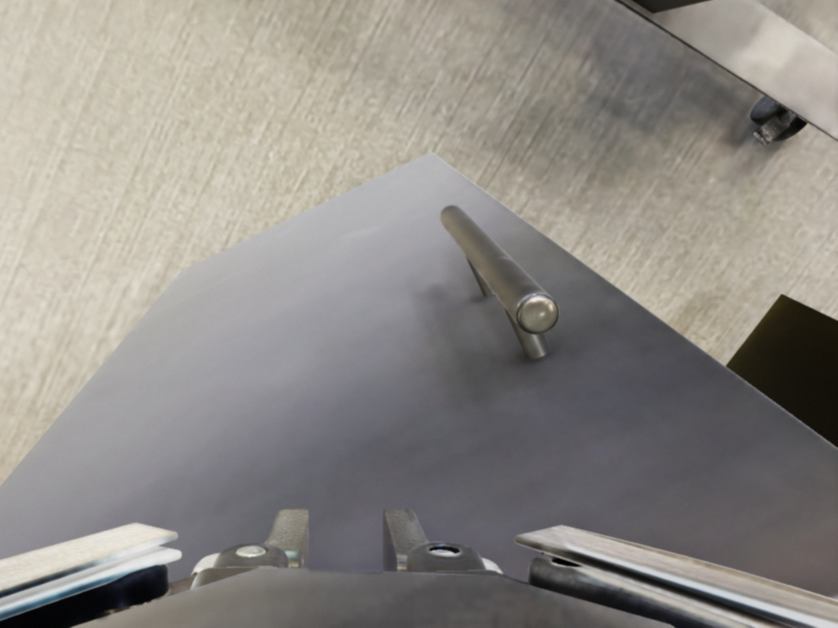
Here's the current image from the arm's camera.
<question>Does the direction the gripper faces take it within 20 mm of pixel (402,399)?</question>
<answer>No</answer>
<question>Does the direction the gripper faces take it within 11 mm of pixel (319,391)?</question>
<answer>No</answer>
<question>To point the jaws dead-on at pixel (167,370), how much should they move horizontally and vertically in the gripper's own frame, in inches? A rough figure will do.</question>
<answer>You'd move 4 in to the left and 1 in up.</answer>
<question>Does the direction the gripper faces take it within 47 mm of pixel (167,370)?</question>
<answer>No</answer>
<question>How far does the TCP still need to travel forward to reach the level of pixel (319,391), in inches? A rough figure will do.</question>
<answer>6 in.</answer>
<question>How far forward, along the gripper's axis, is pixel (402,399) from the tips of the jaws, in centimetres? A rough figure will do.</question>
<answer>Close to 10 cm.</answer>
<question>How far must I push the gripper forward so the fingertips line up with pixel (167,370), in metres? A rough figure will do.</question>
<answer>Estimated 0.29 m.</answer>
